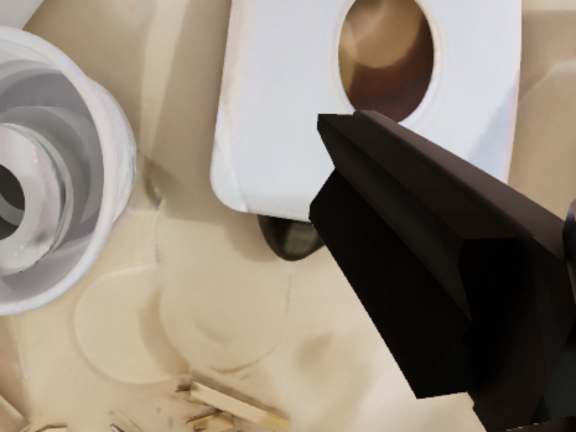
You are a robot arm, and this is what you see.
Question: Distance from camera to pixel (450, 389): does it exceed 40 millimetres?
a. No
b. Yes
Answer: b

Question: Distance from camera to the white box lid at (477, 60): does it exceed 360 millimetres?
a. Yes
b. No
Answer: b

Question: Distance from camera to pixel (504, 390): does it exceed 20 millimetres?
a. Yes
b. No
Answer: a

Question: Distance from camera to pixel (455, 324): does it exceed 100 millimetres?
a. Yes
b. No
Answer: b

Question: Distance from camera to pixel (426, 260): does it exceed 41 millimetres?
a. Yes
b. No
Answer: a

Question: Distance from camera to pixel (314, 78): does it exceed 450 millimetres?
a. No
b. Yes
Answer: a

